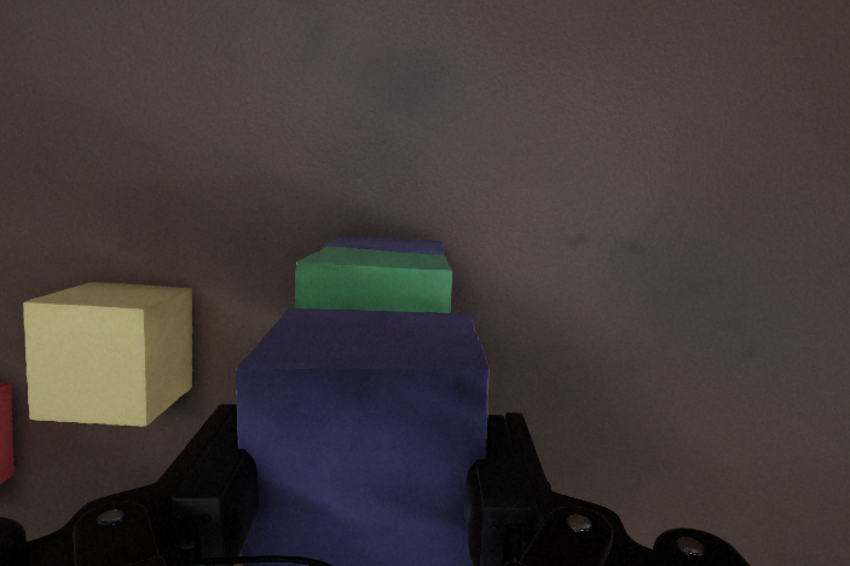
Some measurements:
What is the distance that the fingertips are from the yellow cube near (82,339)?

about 193 mm

